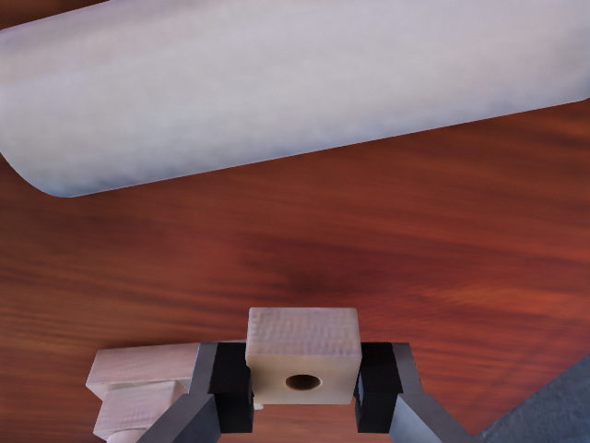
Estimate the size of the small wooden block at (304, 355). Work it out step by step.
Actual size ≈ 2.9 cm
Endpoints: (245, 355), (362, 355)
Size in pixels = 362 − 245 = 117 px
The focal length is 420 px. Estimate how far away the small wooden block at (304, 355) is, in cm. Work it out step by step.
Distance from the camera = focal length × actual size / size in pixels = 420 × 2.9 / 117 = 10.4 cm
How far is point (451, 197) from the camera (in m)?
0.110
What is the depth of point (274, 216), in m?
0.114
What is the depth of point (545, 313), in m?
0.147
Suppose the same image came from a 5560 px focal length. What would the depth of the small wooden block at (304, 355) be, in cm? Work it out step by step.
Distance from the camera = focal length × actual size / size in pixels = 5560 × 2.9 / 117 = 137.8 cm
